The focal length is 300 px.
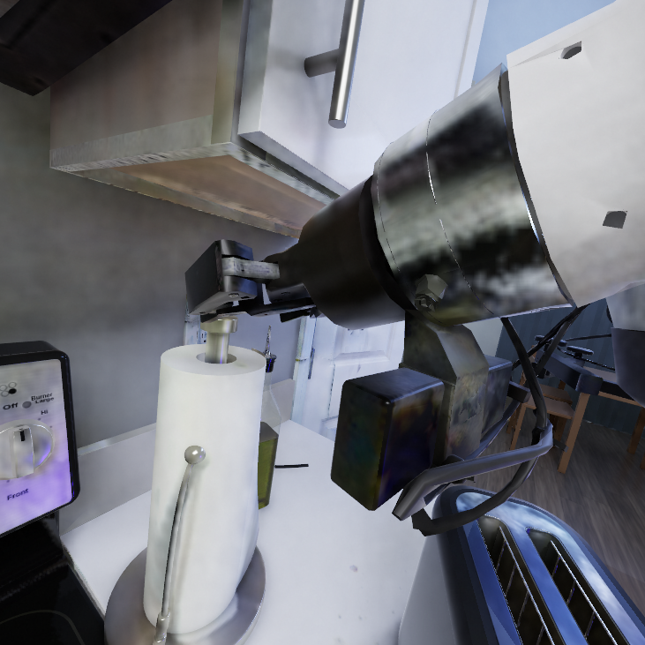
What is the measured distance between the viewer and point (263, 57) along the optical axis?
0.17 m

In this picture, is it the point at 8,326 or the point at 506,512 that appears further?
the point at 8,326

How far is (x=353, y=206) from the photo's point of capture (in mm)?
130

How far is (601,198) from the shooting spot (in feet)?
0.23

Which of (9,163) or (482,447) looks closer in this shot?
(482,447)

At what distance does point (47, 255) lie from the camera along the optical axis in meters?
0.36

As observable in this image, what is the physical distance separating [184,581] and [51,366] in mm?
254

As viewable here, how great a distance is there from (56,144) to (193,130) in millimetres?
252

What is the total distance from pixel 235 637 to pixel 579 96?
1.562 ft

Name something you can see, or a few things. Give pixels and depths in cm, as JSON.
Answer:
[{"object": "paper towel holder", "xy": [235, 624], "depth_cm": 32.4}]

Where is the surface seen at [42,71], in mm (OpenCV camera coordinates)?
(-251, -226, 277)

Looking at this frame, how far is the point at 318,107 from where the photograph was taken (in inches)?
8.39

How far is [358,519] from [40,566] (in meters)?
0.42

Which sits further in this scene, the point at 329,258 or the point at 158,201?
the point at 158,201

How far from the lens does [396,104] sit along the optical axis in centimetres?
31.7

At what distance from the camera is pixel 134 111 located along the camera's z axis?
0.24m

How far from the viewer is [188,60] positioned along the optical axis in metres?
0.20

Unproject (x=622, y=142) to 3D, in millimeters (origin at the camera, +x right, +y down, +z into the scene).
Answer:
(67, -40, 66)
